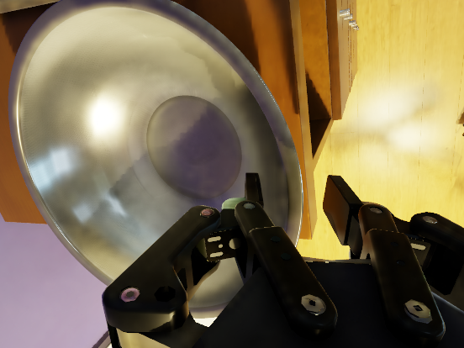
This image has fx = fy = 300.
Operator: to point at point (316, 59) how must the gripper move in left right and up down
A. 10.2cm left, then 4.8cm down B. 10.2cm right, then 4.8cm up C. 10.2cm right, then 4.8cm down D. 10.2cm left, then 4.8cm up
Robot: B
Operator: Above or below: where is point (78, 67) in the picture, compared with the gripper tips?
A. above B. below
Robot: A
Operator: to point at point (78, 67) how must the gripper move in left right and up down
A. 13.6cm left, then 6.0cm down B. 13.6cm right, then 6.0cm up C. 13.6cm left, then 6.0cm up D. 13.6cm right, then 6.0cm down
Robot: C
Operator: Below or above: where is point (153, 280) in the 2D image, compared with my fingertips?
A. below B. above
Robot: A
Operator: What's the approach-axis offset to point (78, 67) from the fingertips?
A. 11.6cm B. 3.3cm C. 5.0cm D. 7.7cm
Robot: C
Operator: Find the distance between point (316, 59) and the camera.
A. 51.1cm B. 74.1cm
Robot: A
